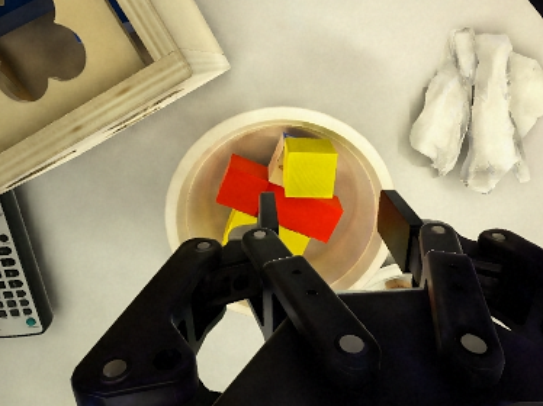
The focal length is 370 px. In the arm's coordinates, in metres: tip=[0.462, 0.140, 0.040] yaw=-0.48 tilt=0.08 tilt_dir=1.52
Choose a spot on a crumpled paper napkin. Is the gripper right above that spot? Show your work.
Crumpled paper napkin: at (519, 84)
Going straight down, the gripper lands at: (313, 173)
Error right in the picture ≈ 0.161 m
Error up in the picture ≈ 0.049 m
Picture right, in the arm's axes = (cos(yaw), sin(yaw)) = (cos(-0.48), sin(-0.48)) = (0.887, -0.462)
Picture up, in the arm's axes = (-sin(yaw), cos(yaw)) = (0.462, 0.887)
Move = error right × picture right + error up × picture up = 0.161 × (0.887, -0.462) + 0.049 × (0.462, 0.887) = (0.165, -0.031) m
Target = tip + move = (0.462, 0.140) + (0.165, -0.031) = (0.627, 0.109) m
Length of the move = √(0.165² + (-0.031)²) = 0.168 m
Lined up (within 0.02 m)? 0.168 ≥ 0.02, so no
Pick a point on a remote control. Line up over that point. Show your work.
Remote control: at (10, 300)
Going straight down, the gripper lands at: (313, 173)
Error right in the picture ≈ -0.236 m
Error up in the picture ≈ -0.119 m
Picture right, in the arm's axes = (cos(yaw), sin(yaw)) = (cos(-0.48), sin(-0.48)) = (0.887, -0.462)
Picture up, in the arm's axes = (-sin(yaw), cos(yaw)) = (0.462, 0.887)
Move = error right × picture right + error up × picture up = -0.236 × (0.887, -0.462) + (-0.119) × (0.462, 0.887) = (-0.264, 0.003) m
Target = tip + move = (0.462, 0.140) + (-0.264, 0.003) = (0.198, 0.143) m
Length of the move = √((-0.264)² + 0.003²) = 0.264 m
Lined up before moving (within 0.02 m)? 0.264 ≥ 0.02, so no
